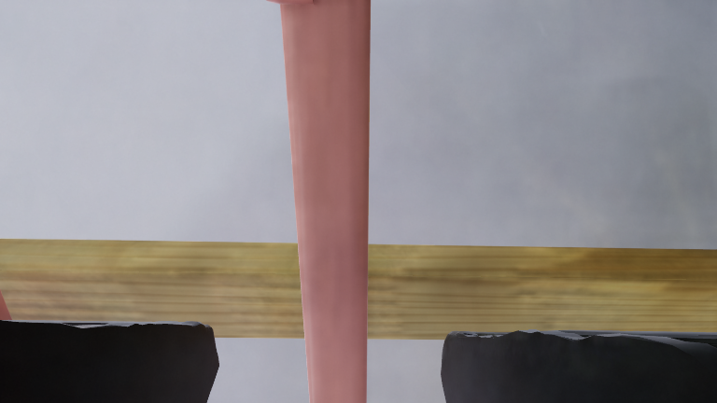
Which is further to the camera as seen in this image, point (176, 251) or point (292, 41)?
point (176, 251)

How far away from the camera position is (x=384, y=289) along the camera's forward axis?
153 mm

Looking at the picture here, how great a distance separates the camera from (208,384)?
0.248 ft

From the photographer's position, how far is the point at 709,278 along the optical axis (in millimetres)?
152

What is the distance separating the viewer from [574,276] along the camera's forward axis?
0.494 ft

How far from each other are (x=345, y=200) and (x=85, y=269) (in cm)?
11.8

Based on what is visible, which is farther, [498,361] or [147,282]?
[147,282]

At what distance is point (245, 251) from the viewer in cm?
15.4

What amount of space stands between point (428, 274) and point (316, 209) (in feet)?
0.252

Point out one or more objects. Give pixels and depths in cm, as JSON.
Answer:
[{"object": "thick pink hanger", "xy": [323, 168], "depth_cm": 8.2}]

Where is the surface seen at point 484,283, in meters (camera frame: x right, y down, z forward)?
(0.049, 0.032, 0.151)

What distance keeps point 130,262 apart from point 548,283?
6.33 inches

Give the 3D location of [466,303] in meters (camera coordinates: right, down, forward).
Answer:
(0.044, 0.042, 0.159)

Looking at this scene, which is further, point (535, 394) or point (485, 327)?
point (485, 327)

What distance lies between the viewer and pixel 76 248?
0.152 metres

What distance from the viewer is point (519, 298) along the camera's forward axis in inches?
6.20

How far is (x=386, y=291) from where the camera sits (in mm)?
154

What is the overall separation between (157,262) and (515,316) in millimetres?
147
